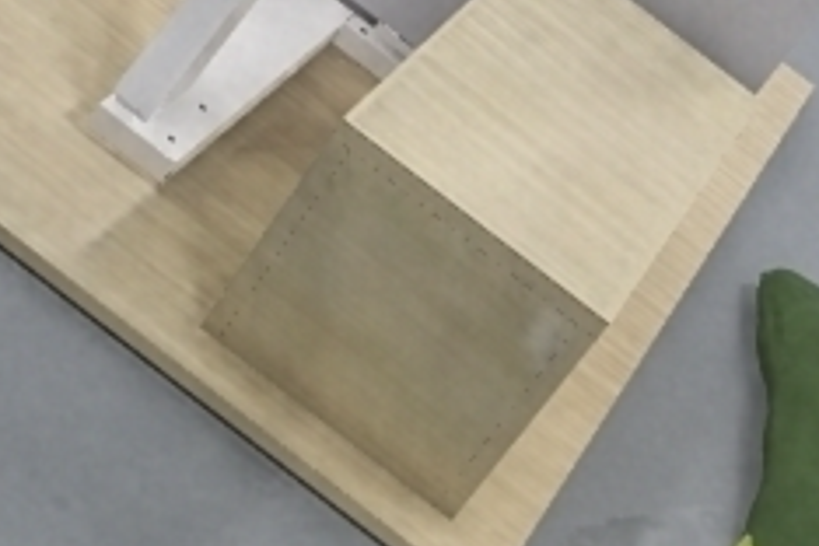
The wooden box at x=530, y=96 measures 25 centimeters across.
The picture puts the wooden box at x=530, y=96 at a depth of 217 centimeters.
